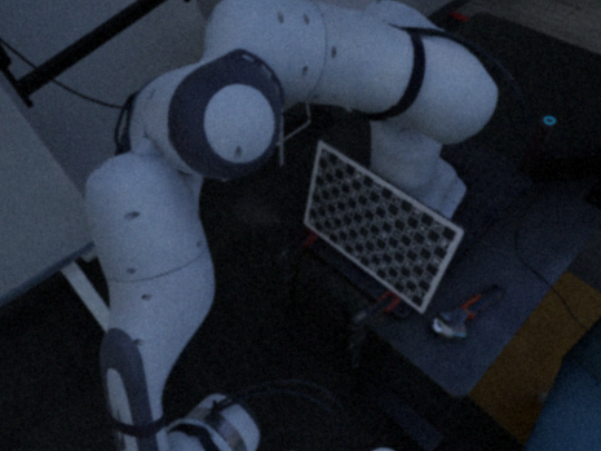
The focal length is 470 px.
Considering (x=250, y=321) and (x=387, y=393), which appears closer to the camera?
(x=387, y=393)

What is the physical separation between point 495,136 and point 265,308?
99.9 centimetres

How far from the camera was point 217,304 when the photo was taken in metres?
1.747

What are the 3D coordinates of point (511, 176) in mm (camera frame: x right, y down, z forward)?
(448, -104, 1000)

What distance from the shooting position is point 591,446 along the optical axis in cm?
96.7

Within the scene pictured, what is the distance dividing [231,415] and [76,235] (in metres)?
0.968

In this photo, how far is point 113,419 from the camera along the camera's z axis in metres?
0.473

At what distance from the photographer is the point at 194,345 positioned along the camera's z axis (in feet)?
5.443

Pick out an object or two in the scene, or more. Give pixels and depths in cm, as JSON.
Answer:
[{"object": "checkerboard calibration board", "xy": [420, 259], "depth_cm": 77.3}]

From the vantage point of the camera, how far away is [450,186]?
884mm

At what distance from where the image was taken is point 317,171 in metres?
0.867

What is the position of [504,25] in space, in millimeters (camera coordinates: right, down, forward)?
(576, -565, 1335)

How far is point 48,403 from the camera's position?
1.583 m

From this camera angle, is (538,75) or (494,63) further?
(538,75)

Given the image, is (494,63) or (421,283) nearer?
(494,63)

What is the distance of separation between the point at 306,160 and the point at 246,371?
0.839m

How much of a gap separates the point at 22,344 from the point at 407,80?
5.773 feet

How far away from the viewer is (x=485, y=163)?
1027mm
